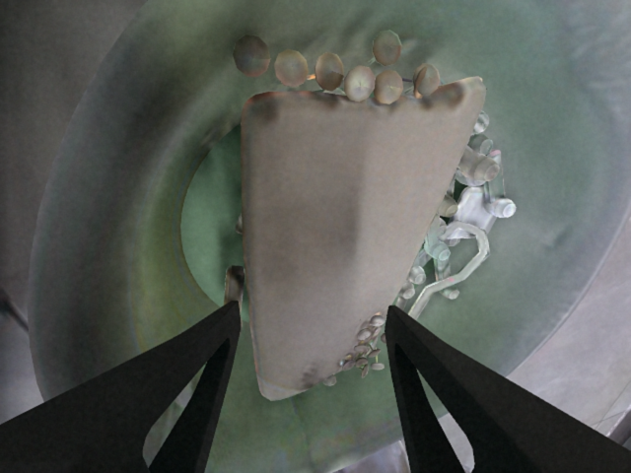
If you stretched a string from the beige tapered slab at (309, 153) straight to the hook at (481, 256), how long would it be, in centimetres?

18.0

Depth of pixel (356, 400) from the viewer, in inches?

8.7

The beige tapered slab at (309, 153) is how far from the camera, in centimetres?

9.8

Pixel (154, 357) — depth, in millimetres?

67

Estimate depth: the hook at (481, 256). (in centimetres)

21.4

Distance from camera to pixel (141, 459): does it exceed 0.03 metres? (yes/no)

yes

